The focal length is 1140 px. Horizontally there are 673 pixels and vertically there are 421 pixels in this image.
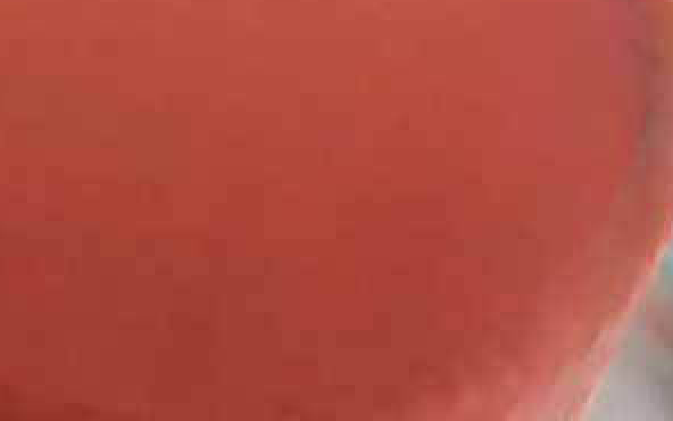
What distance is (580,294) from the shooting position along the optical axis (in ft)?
0.12

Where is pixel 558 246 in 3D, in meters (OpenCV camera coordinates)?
(0.008, 0.001, 0.039)

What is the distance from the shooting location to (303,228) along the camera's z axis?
0.129 ft

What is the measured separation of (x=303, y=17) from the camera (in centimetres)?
4.5

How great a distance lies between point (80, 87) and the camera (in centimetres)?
4.3

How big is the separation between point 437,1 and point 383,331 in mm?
15

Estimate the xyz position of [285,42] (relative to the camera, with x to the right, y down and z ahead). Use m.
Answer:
(-0.002, -0.007, 0.044)

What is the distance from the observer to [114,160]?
41 millimetres

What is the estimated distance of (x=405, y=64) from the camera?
1.71 inches

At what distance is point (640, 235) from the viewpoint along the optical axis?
40mm

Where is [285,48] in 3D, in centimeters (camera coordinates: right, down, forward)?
(-0.2, -0.6, 4.4)

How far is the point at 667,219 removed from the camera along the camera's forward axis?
40 mm

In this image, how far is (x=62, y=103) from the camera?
0.04 metres
